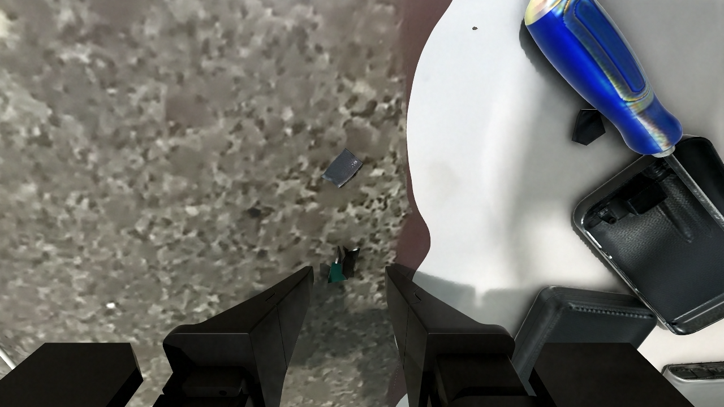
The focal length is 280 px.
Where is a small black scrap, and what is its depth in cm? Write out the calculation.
Pixel: (582, 131)
Endpoints: (586, 145), (594, 109)
Span in pixels = √((594 - 586)² + (145 - 109)²) = 37 px
Real span ≈ 1.8 cm
Depth = focal length · real span / span in pixels = 280 · 1.8 / 37 = 13.6 cm
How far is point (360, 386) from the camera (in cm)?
23.6
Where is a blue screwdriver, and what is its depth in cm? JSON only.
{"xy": [588, 69], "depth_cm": 11.5}
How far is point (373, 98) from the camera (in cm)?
13.9
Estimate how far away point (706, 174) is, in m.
0.153
